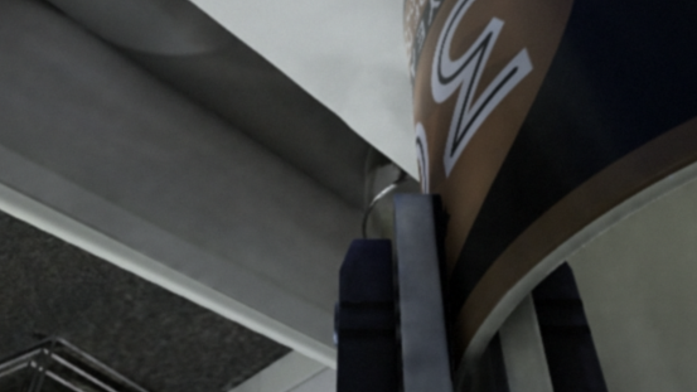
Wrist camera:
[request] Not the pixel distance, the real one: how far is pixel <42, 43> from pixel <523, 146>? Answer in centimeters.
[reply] 37.8 centimeters
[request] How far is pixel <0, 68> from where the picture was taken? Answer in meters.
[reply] 0.358 meters
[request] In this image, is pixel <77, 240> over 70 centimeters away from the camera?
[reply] Nope
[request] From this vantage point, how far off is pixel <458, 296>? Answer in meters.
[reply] 0.077 meters
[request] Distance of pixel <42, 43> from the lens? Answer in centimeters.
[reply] 38.9 centimeters
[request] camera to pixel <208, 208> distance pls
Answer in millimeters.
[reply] 414 millimeters
